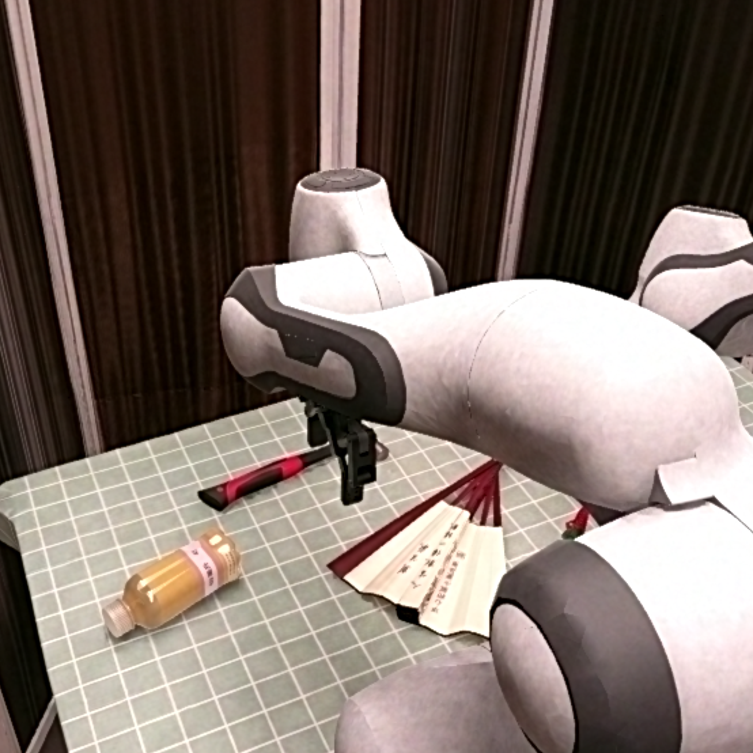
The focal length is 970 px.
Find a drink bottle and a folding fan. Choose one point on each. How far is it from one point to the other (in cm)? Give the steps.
Drink bottle: at (199, 564), depth ≈ 121.5 cm
Folding fan: at (417, 571), depth ≈ 124.3 cm
Offset in the image plane ≈ 27.9 cm
Depth offset = 124.3 − 121.5 = 2.8 cm
Total distance = √(offset in the image plane² + depth offset²) = √(27.9² + 2.8²) = 28.0 cm
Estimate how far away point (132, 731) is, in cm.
109.2
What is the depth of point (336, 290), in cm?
73.6
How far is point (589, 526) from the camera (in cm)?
133.2
